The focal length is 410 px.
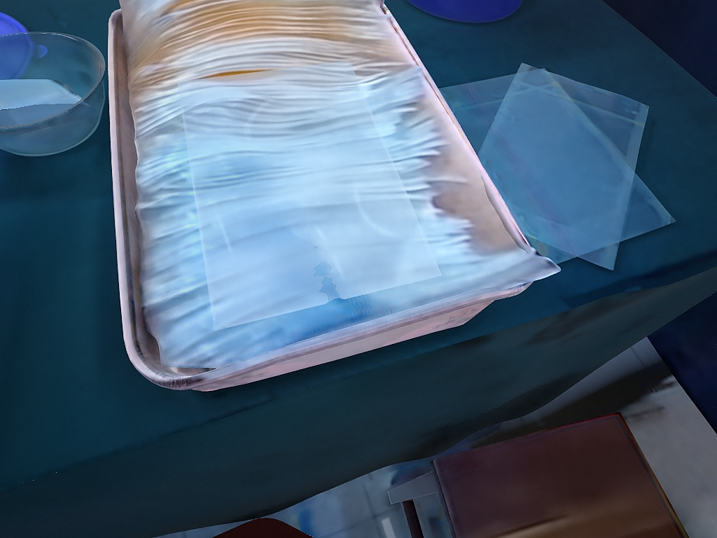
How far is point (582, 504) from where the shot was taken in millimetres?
523

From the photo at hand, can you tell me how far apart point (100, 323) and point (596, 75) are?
547mm

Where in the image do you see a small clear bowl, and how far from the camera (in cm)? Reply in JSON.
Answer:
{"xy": [82, 64], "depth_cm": 35.9}

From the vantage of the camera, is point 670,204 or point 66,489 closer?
point 66,489

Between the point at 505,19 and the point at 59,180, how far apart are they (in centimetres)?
52.2

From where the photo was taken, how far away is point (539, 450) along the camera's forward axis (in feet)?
1.81

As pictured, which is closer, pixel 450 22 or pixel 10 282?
pixel 10 282

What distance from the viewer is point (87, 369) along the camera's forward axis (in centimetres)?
25.9

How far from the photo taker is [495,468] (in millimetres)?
537

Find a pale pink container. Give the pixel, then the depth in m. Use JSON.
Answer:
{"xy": [189, 378], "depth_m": 0.189}

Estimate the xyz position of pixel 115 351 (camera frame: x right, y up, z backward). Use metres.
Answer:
(-0.155, -0.053, -0.266)

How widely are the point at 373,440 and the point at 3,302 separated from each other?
390mm

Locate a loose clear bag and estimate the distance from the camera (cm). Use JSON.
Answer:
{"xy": [532, 143], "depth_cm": 39.0}

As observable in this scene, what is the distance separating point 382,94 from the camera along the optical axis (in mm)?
298

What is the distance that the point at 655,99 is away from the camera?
45.6cm

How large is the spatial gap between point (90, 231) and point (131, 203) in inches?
3.57

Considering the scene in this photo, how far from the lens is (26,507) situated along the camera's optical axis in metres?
0.26

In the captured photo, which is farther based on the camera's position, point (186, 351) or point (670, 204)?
point (670, 204)

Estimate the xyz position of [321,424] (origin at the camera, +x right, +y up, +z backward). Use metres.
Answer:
(-0.031, -0.132, -0.352)

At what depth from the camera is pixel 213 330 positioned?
7.94 inches
